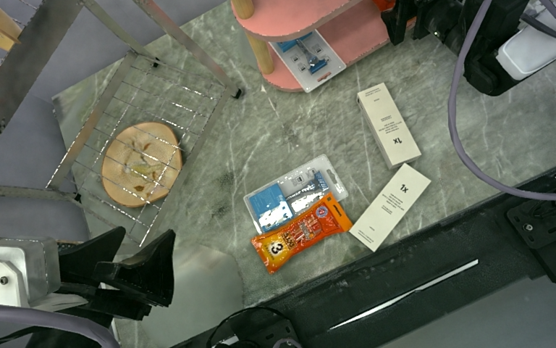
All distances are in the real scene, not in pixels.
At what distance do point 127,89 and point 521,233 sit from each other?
0.895 m

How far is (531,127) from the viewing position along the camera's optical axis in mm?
532

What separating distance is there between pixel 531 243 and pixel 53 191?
36.32 inches

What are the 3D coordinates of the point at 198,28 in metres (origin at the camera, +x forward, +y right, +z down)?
(0.742, -0.208, -0.377)

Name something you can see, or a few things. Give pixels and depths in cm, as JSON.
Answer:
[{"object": "white box", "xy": [402, 197], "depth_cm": 51.5}, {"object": "silver metal dish rack", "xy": [24, 75], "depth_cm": 30.0}, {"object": "blue razor pack", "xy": [312, 48], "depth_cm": 62.9}, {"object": "orange razor pack", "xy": [283, 239], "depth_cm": 54.7}]

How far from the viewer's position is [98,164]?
2.312 ft

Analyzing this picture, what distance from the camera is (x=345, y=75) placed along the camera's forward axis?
2.064 ft

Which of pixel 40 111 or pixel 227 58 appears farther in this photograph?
pixel 40 111

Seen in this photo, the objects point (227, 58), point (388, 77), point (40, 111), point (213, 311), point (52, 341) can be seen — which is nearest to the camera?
point (52, 341)

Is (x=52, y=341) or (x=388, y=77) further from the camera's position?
(x=388, y=77)

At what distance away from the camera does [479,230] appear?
507 mm

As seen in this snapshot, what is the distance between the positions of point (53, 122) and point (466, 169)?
102.4 centimetres

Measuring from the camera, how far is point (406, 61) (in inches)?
23.97

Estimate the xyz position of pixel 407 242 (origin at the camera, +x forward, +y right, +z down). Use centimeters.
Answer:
(52.5, 23.8, 12.6)

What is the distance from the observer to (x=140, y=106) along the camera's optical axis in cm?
72.1

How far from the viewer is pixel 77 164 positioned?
717 mm

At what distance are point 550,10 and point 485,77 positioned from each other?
15.6cm

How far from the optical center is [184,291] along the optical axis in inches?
23.18
